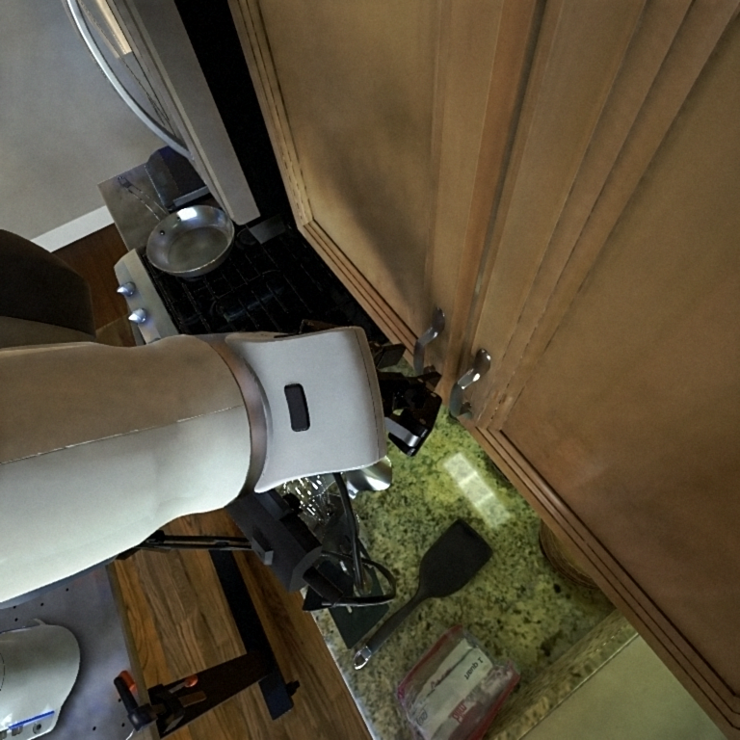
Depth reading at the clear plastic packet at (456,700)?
about 67.6 centimeters

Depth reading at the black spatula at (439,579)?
about 82.9 centimeters

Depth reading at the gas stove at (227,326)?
about 115.3 centimeters

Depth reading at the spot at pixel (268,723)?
about 147.5 centimeters

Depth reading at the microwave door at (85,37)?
about 42.8 centimeters

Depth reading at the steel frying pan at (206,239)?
about 129.7 centimeters

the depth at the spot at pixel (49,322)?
about 20.7 centimeters

